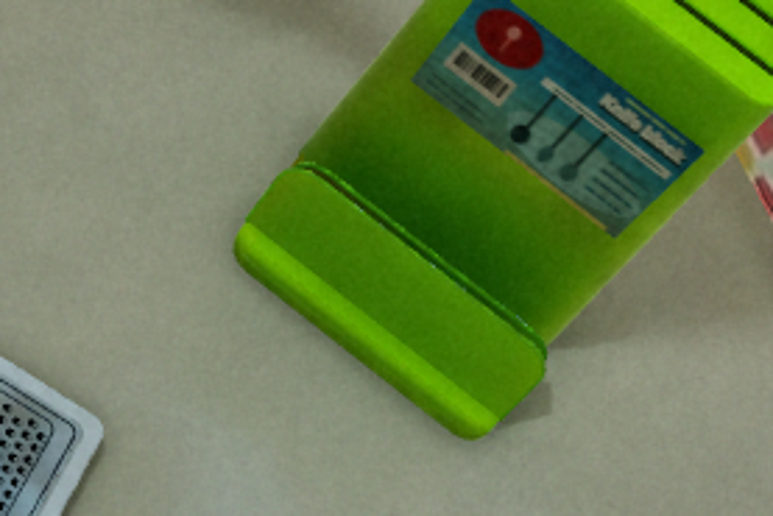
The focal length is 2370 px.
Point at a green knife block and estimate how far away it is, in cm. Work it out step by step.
Pixel: (545, 177)
Edge pixels: (393, 38), (642, 245)
Apparent size = sqrt((642 - 393)^2 + (245 - 38)^2) = 324 px
Actual size: about 12.5 cm
Depth = focal length * actual size / apparent size = 2370 * 12.5 / 324 = 91.4 cm
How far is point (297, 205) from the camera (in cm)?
95.4
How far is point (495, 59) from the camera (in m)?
0.887
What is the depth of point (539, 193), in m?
0.923
